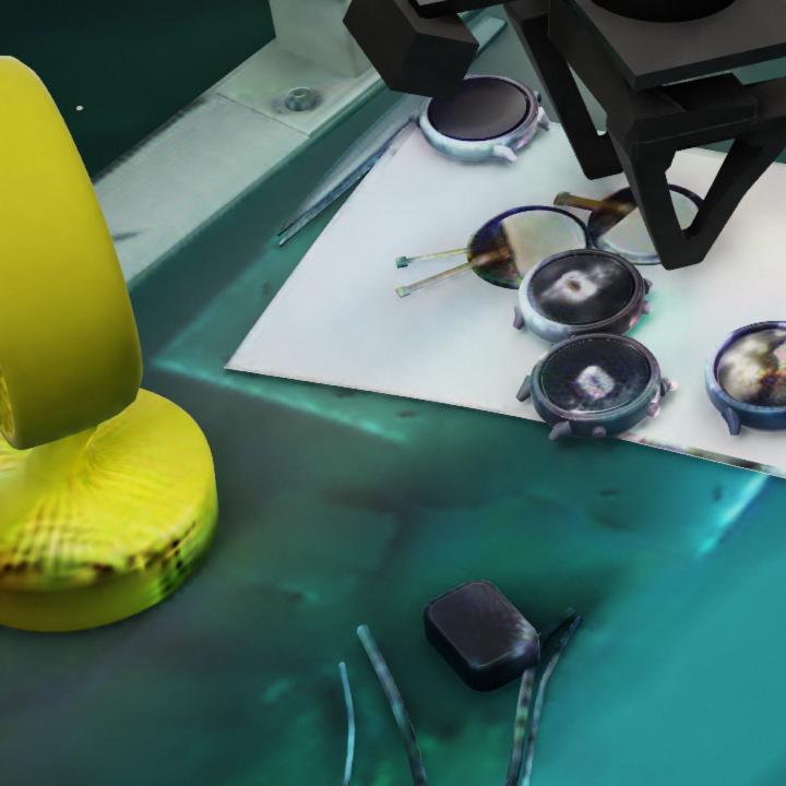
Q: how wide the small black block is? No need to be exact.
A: 3 centimetres.
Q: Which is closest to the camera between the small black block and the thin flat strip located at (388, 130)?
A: The small black block.
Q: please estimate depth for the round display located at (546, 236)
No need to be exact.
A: 124 centimetres.
